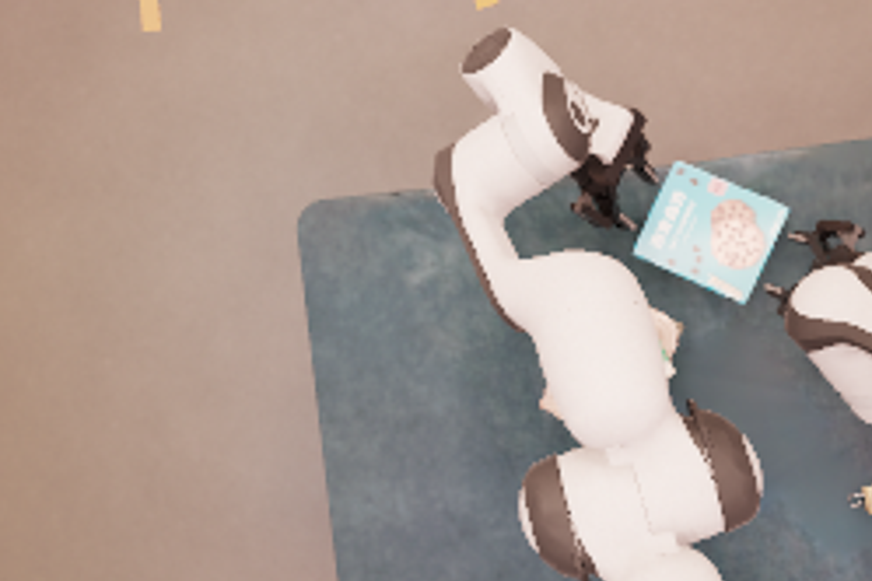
### Estimate the camera's range to the light blue cookie box @ (688, 218).
A. 1.32 metres B. 1.97 metres
A. 1.32 metres

### How wide is the light blue cookie box @ (688, 218), so I know how far to open the claw?
A. 0.07 metres B. 0.15 metres
B. 0.15 metres

